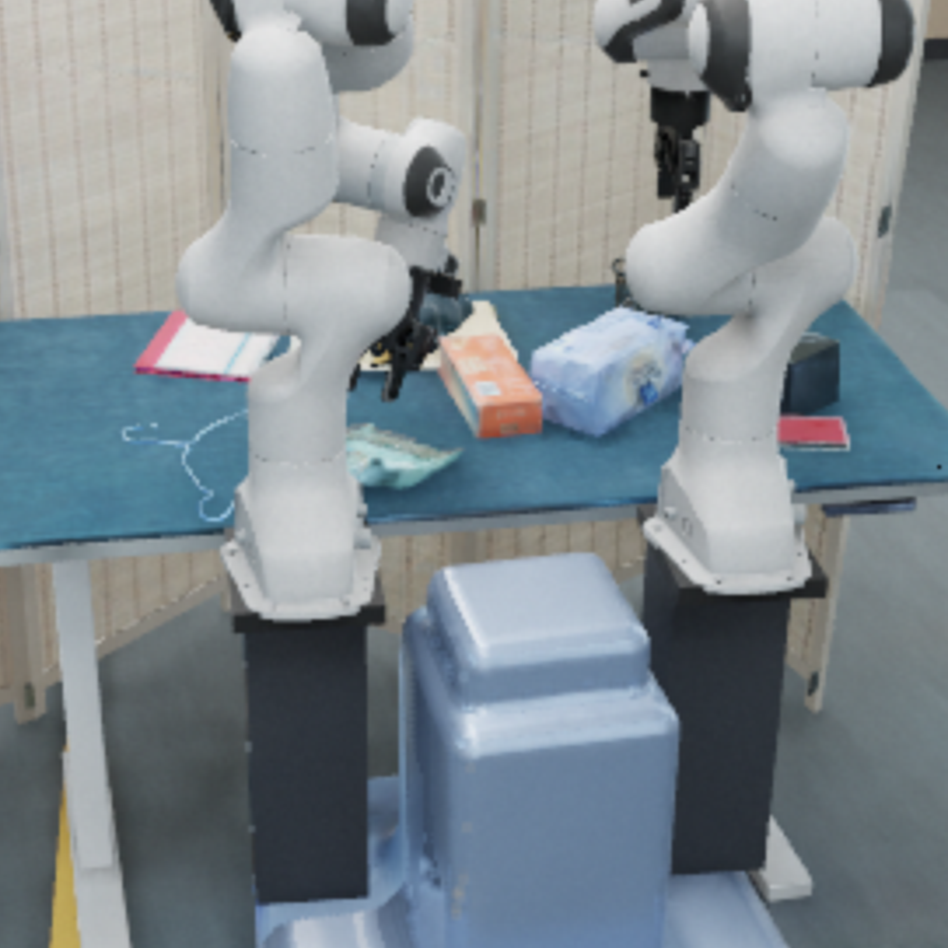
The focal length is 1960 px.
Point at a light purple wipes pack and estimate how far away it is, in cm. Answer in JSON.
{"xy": [603, 355], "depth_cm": 257.4}
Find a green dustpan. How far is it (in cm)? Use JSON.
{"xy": [400, 467], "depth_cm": 243.7}
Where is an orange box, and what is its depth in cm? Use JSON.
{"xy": [494, 379], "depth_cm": 263.3}
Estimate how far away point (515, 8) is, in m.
2.957
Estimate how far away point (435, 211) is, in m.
2.359
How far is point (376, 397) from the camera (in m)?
2.713
